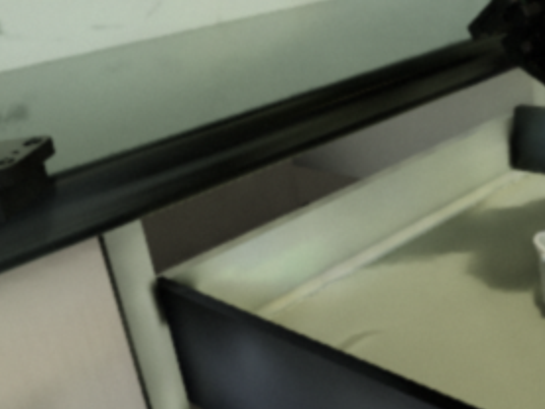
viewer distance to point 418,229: 797 mm
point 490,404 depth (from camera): 491 mm
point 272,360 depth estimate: 512 mm
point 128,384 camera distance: 577 mm
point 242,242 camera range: 673 mm
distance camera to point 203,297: 572 mm
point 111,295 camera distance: 556 mm
